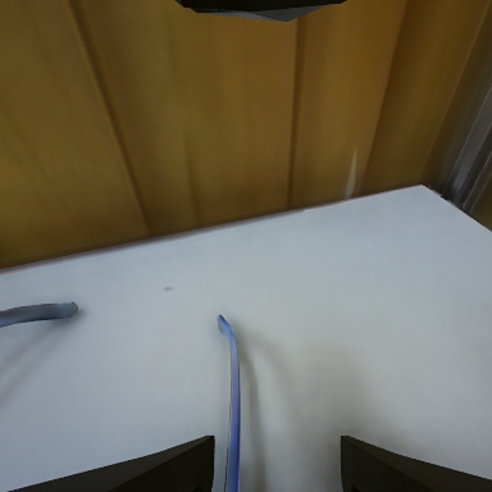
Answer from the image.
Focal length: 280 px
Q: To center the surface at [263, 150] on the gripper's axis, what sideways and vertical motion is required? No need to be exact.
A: 0 inches left, 6 inches up
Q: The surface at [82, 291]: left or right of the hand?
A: Left
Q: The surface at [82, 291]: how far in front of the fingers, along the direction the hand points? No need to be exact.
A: 3 inches
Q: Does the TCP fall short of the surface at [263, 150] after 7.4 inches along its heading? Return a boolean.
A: False
